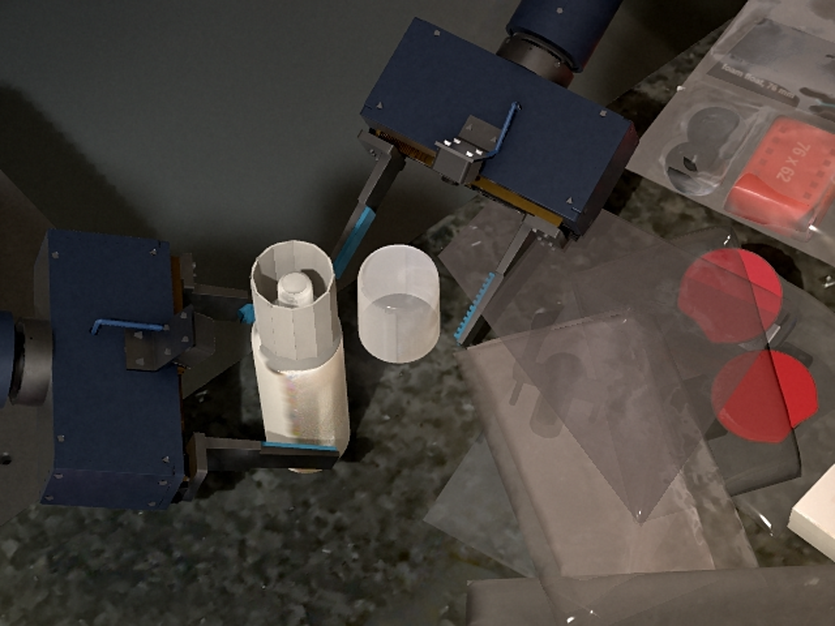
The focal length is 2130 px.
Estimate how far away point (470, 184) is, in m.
1.35
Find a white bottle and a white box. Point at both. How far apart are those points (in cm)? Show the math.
White bottle: pixel (302, 363), depth ≈ 120.7 cm
White box: pixel (813, 541), depth ≈ 128.8 cm
Difference across the image ≈ 32.4 cm
Depth difference = 128.8 - 120.7 = 8.1 cm
Straight-line distance = √(difference across the image² + depth difference²) = √(32.4² + 8.1²) = 33.4 cm
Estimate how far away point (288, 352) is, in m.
1.20
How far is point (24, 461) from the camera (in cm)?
177.9
